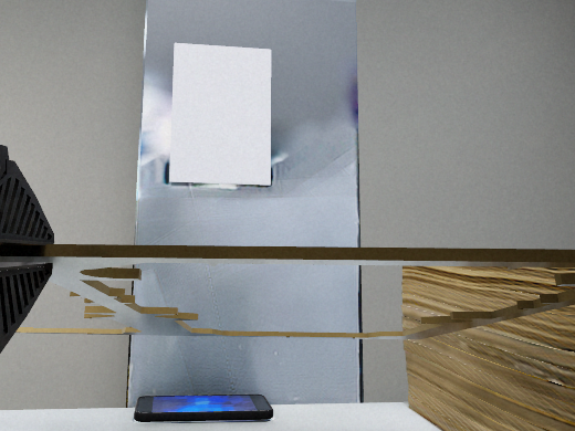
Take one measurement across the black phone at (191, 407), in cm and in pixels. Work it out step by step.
Real size ≈ 16.9 cm
Endpoints: (135, 409), (270, 406)
Size in pixels = √((270 - 135)² + (409 - 406)²) = 135 px
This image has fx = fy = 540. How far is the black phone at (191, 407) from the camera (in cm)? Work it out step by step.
Distance = focal length · real size / size in pixels = 540 · 16.9 / 135 = 67.6 cm
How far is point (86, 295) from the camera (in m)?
0.286
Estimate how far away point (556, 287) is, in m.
0.456
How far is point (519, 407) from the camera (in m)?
0.501
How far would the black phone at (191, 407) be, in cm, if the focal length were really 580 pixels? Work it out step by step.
Distance = focal length · real size / size in pixels = 580 · 16.9 / 135 = 72.6 cm
